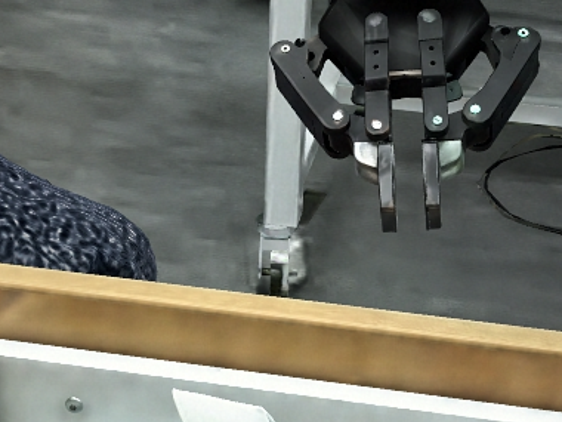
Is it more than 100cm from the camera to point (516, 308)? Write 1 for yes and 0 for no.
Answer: 1
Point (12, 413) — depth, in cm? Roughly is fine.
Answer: roughly 70cm
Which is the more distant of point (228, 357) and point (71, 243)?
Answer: point (71, 243)
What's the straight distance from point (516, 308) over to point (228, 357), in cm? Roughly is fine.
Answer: roughly 172cm
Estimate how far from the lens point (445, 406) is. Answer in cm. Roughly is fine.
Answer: roughly 66cm
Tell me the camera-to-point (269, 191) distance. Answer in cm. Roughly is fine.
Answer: roughly 231cm
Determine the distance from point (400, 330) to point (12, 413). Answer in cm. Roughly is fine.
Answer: roughly 19cm
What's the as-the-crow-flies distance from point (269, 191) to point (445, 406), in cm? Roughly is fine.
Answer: roughly 166cm
